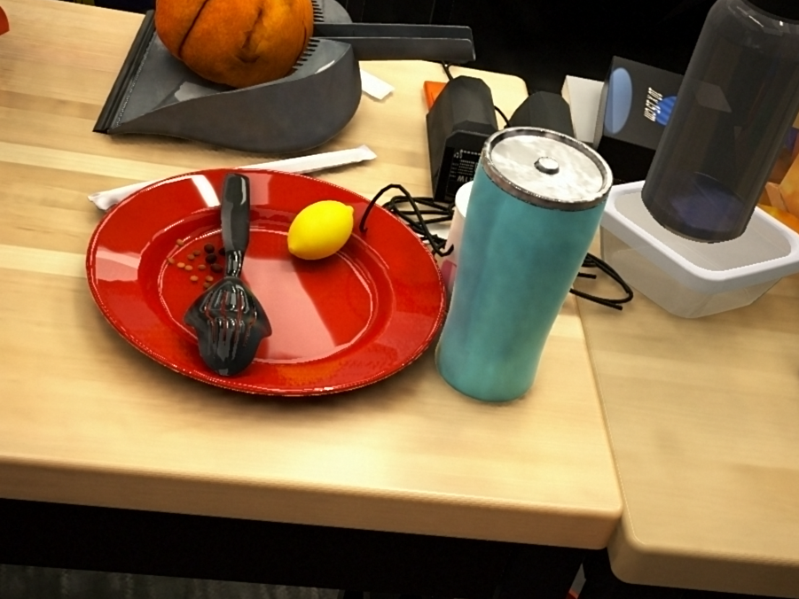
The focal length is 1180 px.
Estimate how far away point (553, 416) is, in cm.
84.1
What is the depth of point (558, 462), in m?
0.807
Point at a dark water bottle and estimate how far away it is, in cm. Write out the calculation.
Location: (689, 181)
Edge pixels: (689, 240), (773, 15)
Size in pixels = sqrt((773 - 689)^2 + (240 - 15)^2) = 240 px
True size: about 18.6 cm
Depth = focal length * true size / size in pixels = 1180 * 18.6 / 240 = 91.5 cm
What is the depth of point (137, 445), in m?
0.737
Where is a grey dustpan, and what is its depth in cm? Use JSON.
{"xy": [328, 93], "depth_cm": 101.2}
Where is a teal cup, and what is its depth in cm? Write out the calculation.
Location: (511, 316)
Edge pixels: (455, 271), (563, 303)
Size in pixels = sqrt((563 - 455)^2 + (303 - 271)^2) = 113 px
True size: about 7.5 cm
Depth = focal length * true size / size in pixels = 1180 * 7.5 / 113 = 78.3 cm
